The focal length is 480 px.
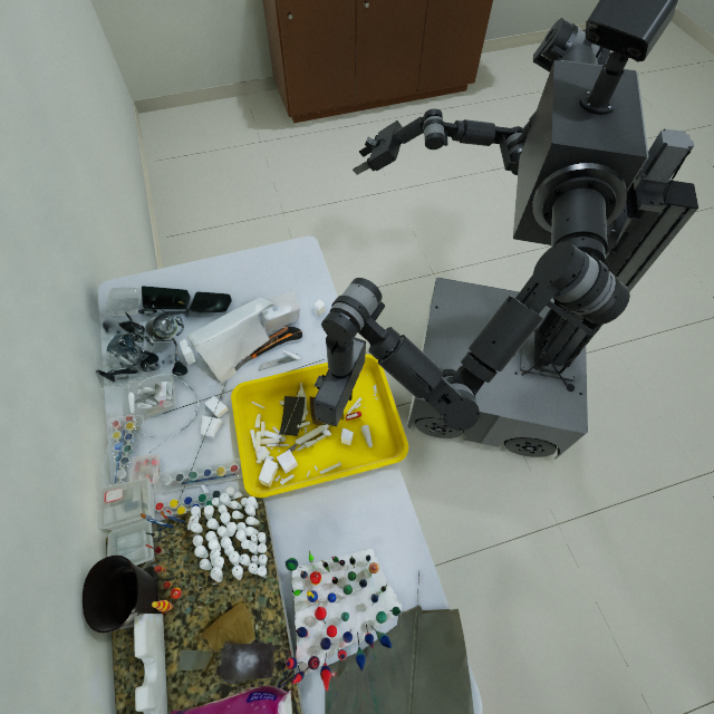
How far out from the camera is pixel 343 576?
891 mm

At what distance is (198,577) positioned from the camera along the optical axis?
885 mm

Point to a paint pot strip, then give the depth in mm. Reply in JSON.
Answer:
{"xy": [219, 472], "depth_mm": 1014}

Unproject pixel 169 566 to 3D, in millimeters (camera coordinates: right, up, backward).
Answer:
(-354, -393, -894)

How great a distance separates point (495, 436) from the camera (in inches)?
68.02

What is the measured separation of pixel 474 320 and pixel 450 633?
1132 mm

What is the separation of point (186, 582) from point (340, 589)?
28.5 cm

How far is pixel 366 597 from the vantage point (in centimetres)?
87.3

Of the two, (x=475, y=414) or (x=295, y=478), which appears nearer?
(x=475, y=414)

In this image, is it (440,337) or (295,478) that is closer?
(295,478)

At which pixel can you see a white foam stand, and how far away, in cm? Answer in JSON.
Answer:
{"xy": [338, 597], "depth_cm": 87.3}

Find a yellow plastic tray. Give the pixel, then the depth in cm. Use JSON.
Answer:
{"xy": [369, 388], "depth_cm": 113.7}

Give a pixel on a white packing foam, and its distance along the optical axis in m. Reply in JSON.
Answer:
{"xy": [156, 701], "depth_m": 0.749}

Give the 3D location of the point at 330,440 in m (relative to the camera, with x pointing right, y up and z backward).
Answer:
(-0.059, -0.187, -1.071)

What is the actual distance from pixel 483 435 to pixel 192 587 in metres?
1.166

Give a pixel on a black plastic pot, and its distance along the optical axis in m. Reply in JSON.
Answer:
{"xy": [109, 596], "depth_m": 0.859}

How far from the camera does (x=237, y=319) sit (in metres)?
1.128

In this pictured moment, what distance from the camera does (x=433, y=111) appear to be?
1424 millimetres

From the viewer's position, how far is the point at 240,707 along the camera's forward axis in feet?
2.416

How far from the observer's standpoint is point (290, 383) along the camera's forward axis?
1.129 m

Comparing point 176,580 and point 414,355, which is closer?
point 414,355

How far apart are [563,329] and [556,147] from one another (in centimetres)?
68.7

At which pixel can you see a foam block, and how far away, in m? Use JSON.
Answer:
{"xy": [272, 321], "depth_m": 1.182}
